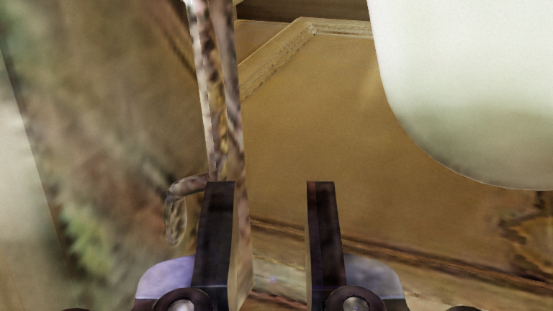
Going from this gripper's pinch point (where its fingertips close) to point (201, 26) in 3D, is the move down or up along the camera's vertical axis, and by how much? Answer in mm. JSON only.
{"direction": "up", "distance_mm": 51}

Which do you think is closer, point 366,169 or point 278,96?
point 366,169

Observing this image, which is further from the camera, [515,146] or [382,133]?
[382,133]

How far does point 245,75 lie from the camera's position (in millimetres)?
637

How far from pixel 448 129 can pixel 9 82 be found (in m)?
0.096

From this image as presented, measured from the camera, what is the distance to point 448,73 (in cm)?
8.0

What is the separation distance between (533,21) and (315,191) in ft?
0.235

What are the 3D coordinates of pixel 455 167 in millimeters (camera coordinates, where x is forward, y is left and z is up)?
(87, -29, -2)

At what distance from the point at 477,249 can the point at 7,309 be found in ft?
0.991

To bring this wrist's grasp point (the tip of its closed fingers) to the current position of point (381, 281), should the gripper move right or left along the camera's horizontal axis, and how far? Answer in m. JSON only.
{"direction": "right", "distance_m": 0.024}

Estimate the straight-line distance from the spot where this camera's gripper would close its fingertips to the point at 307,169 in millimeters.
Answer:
319

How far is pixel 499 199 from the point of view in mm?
412

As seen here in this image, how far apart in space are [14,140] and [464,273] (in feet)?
0.920

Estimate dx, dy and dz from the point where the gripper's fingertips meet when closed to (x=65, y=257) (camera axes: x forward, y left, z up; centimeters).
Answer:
(0.2, 5.6, -1.3)

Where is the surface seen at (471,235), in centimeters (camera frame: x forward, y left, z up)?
(37.6, -13.8, -5.6)

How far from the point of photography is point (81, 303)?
15.6 cm

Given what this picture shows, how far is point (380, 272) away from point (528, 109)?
5.1 centimetres

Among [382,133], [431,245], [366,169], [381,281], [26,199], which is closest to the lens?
[381,281]

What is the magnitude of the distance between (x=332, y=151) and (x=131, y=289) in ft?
1.078

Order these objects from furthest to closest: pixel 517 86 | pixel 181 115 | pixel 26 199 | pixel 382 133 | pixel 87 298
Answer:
pixel 382 133, pixel 181 115, pixel 87 298, pixel 26 199, pixel 517 86

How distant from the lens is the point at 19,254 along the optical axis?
13.8cm

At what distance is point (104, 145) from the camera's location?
0.154 meters

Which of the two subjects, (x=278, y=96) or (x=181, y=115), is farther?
(x=278, y=96)

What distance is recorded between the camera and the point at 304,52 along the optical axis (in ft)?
2.382

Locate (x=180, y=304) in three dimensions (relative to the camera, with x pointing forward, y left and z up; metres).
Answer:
(0.100, 0.018, -0.028)

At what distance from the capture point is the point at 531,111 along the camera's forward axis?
7.8cm

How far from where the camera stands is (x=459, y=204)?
40.8 centimetres
